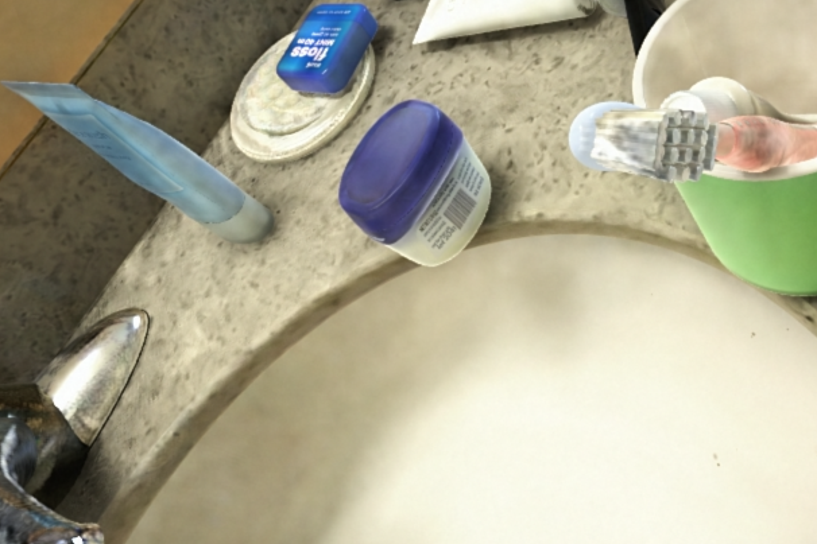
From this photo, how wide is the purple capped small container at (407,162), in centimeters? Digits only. 6.0
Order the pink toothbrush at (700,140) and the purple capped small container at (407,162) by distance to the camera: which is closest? pink toothbrush
